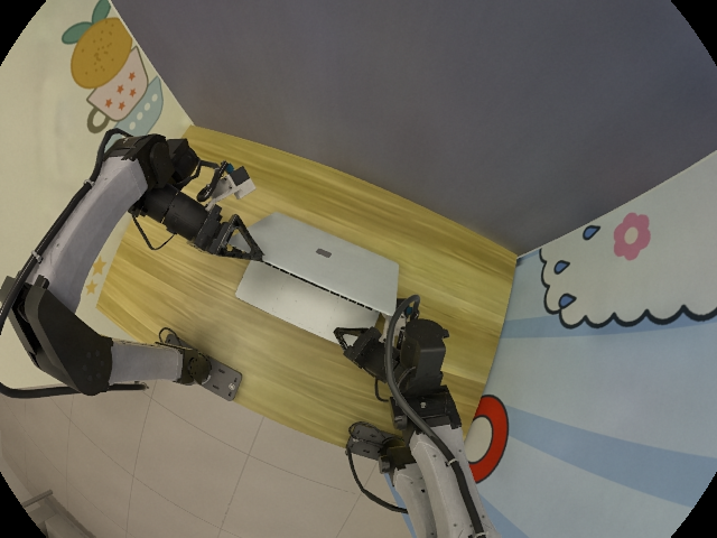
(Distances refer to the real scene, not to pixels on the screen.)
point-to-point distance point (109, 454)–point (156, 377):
65.6 inches
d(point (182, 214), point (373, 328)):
13.4 inches
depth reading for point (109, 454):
38.0 inches
